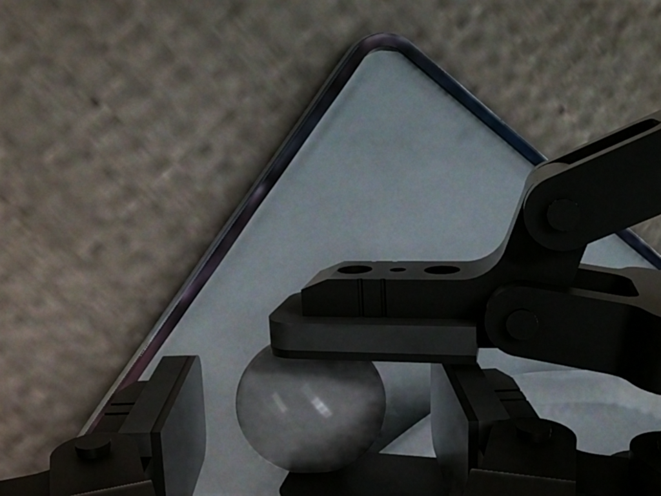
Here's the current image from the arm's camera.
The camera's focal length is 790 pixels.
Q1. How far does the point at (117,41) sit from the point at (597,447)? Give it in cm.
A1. ~19.8 cm

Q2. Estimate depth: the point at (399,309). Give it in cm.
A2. ~13.7 cm

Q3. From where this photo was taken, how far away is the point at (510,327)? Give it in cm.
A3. ~12.7 cm

